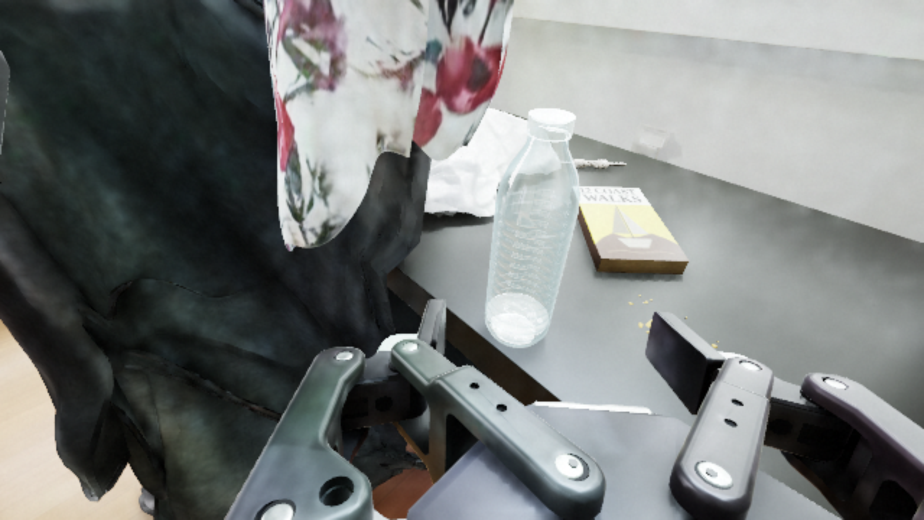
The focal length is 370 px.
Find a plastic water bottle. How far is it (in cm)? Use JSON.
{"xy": [537, 176], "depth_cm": 23.8}
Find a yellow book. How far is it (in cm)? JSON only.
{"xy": [638, 231], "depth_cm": 46.4}
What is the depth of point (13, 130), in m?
0.284
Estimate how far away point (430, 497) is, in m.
0.068
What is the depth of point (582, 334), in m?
0.353
